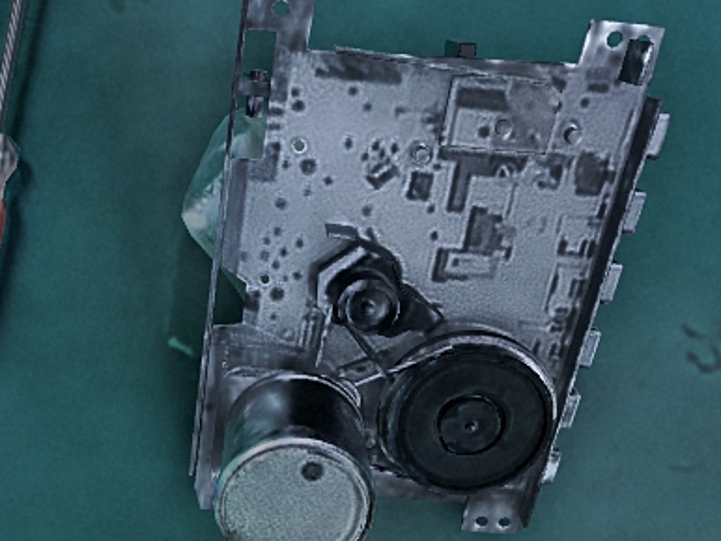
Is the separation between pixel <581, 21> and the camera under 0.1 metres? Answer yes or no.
no
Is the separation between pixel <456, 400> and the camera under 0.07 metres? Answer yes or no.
no
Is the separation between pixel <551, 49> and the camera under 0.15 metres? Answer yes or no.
no
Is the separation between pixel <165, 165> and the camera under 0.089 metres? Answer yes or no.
no
